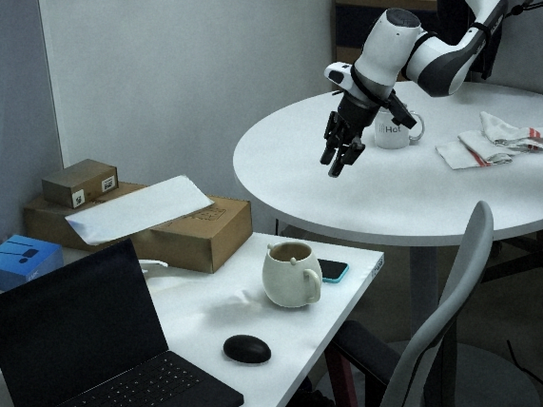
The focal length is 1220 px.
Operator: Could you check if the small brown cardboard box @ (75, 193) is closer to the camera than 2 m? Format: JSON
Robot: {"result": false}
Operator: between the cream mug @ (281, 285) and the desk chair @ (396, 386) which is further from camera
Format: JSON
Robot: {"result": "cream mug"}
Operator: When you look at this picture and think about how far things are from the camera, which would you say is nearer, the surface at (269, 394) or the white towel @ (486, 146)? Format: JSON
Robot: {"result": "surface at (269, 394)"}
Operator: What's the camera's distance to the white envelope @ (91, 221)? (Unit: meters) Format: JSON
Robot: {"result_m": 2.5}
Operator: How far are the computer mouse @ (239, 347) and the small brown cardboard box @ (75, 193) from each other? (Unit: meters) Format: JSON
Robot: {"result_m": 0.6}
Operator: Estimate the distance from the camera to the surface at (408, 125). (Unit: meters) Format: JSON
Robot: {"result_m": 2.4}
